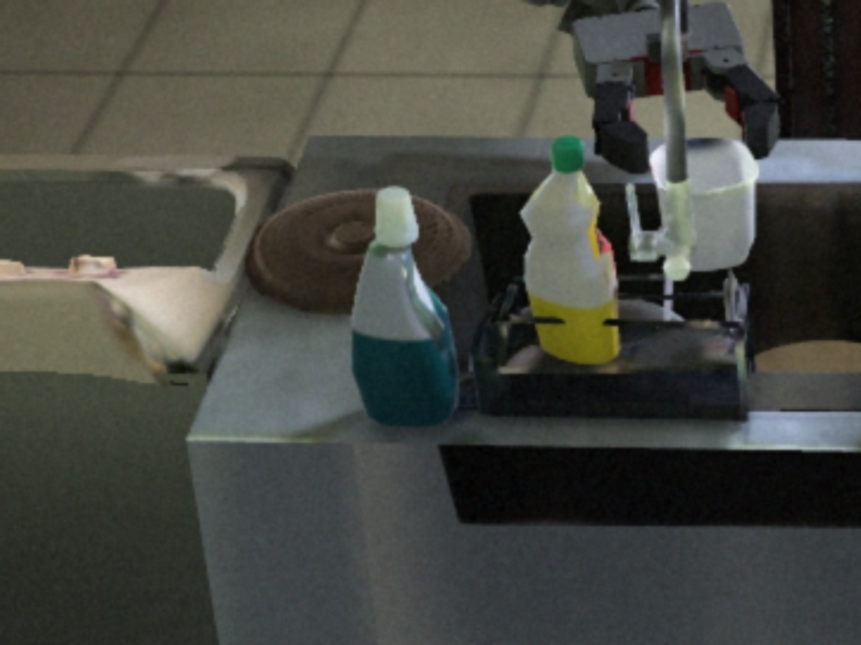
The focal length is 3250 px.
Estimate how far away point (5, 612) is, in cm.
366.9
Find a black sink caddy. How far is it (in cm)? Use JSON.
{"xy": [545, 386], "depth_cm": 333.5}
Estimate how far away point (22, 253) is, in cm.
390.3
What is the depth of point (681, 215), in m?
3.163
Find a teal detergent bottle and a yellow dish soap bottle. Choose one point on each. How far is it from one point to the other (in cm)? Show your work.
Teal detergent bottle: pixel (398, 370), depth: about 327.3 cm
Yellow dish soap bottle: pixel (567, 270), depth: about 323.0 cm
Offset across the image: about 19.7 cm
Depth offset = 327.3 - 323.0 = 4.3 cm
Distance = sqrt(offset across the image^2 + depth offset^2) = sqrt(19.7^2 + 4.3^2) = 20.2 cm
